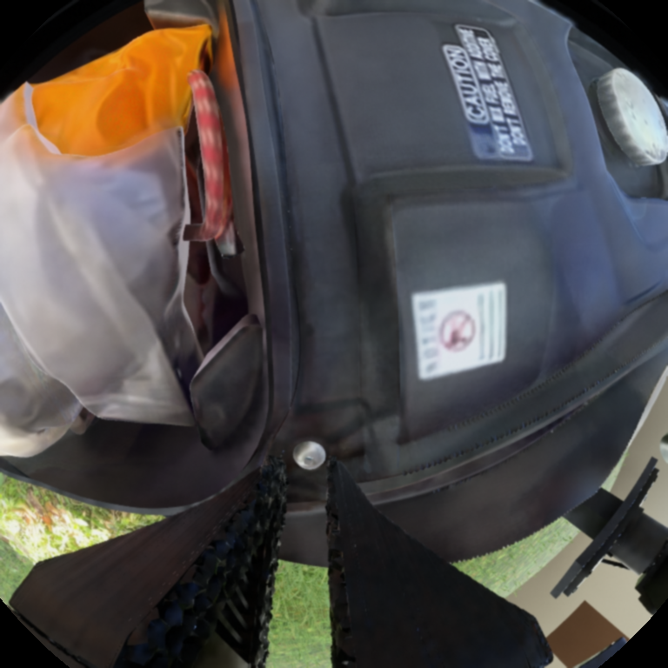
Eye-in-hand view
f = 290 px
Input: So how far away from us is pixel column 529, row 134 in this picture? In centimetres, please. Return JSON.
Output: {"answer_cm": 7.6}
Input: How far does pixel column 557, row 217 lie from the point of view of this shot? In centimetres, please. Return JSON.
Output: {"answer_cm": 7.6}
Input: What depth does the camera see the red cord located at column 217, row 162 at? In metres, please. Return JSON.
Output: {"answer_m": 0.114}
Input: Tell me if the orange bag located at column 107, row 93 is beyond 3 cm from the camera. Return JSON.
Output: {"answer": true}
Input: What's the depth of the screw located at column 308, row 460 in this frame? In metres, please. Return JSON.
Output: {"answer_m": 0.095}
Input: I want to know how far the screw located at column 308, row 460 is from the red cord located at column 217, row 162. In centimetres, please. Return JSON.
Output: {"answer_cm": 13.4}
